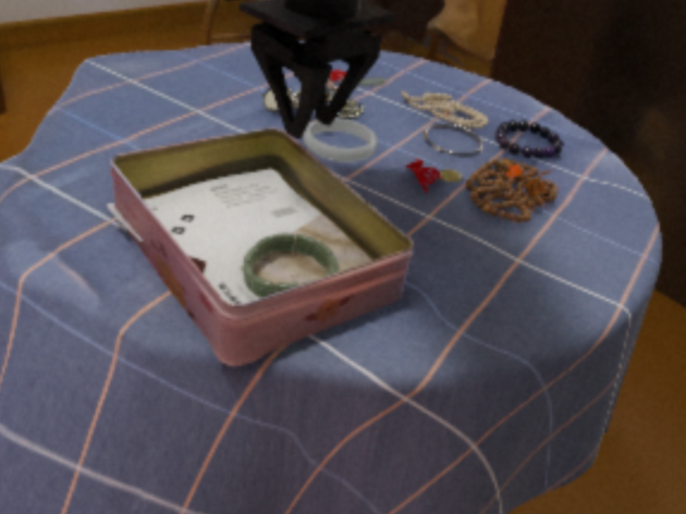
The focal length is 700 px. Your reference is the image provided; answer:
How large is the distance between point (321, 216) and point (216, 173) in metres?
0.101

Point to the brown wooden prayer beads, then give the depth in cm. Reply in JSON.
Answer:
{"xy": [505, 168], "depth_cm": 69.5}

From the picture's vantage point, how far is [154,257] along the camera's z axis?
521 millimetres

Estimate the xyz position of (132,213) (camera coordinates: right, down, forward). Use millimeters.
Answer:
(-156, -34, 536)

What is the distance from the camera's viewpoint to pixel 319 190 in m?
0.598

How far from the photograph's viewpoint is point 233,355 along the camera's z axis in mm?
456

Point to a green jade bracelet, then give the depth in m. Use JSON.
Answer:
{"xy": [273, 245], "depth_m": 0.541}

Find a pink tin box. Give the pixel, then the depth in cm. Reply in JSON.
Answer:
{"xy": [364, 288], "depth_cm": 49.3}

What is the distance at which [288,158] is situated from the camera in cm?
62.8

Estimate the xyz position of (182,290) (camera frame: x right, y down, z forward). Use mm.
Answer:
(-108, 20, 488)

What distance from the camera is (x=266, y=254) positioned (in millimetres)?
542

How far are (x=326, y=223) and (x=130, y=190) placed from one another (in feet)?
0.513

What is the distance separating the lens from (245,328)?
1.459 ft

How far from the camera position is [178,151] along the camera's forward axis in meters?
0.584

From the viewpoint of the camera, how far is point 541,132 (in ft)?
2.563
